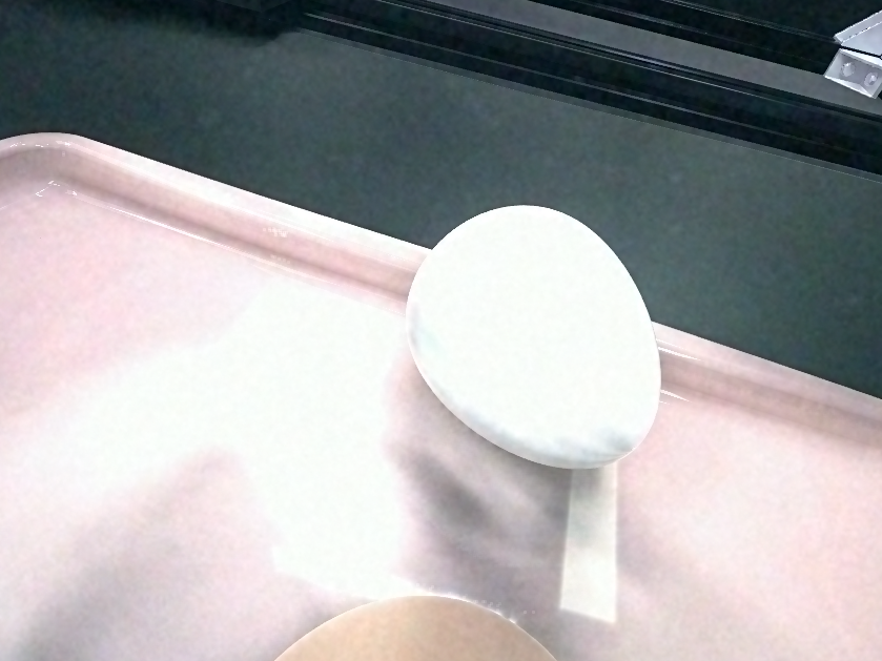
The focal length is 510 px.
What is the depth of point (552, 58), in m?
0.23
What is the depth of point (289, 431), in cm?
8.8
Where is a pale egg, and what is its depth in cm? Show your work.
Position in the image: (498, 316)
Endpoints: (441, 240), (642, 441)
Apparent size = √((642 − 441)² + (441 − 240)²) = 284 px
Physical size ≈ 4.1 cm
Distance = focal length × physical size / apparent size = 510 × 4.1 / 284 = 7.4 cm
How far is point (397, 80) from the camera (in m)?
0.21
